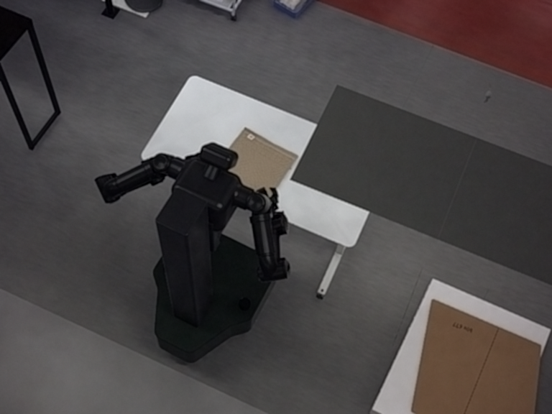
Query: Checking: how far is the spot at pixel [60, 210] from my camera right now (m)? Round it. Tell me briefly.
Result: Depth: 4.7m.
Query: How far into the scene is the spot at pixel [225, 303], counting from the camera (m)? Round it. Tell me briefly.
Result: 4.1m or so.
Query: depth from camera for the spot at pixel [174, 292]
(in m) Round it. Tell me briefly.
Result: Roughly 3.7m from the viewpoint.
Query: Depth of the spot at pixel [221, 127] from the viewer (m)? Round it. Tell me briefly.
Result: Maybe 4.1m.
